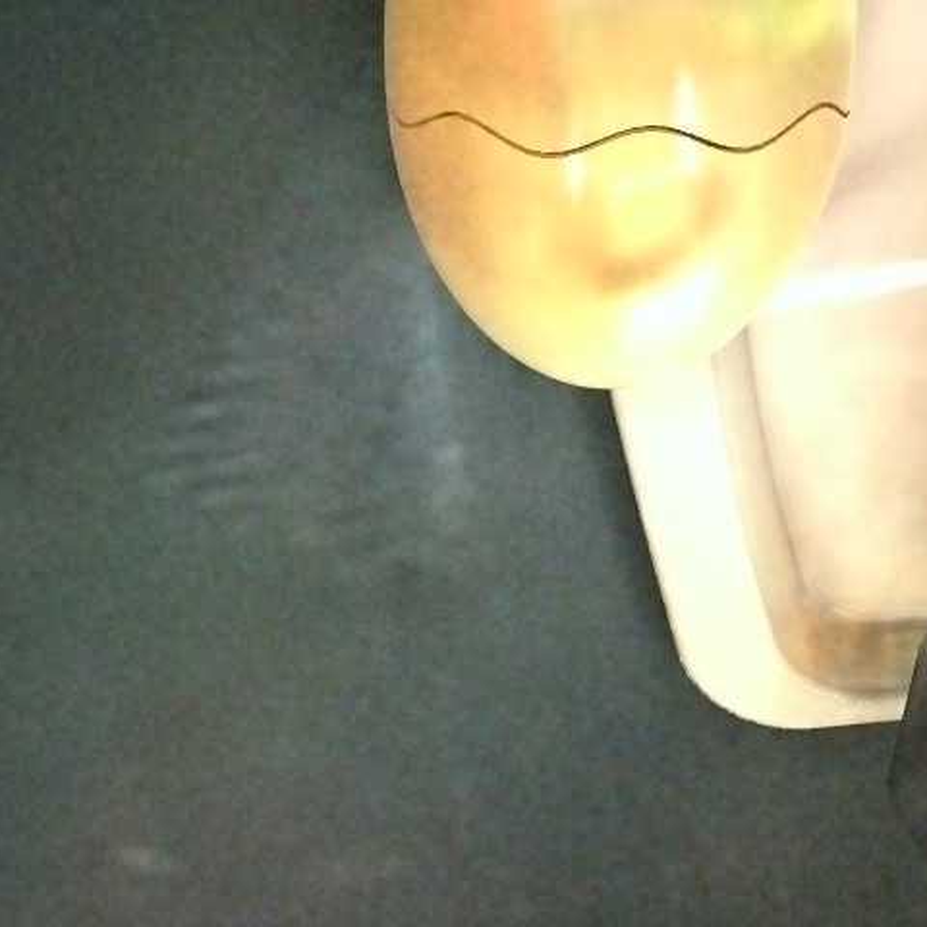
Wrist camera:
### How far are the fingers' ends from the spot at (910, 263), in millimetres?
around 103 mm

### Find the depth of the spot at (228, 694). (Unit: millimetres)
around 206 mm

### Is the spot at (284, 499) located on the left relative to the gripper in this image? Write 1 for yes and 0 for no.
1

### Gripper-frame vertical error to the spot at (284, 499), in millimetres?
down 38 mm

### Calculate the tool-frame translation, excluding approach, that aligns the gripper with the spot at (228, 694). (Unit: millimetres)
left 36 mm, down 74 mm

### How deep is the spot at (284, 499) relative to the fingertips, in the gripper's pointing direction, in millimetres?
around 89 mm

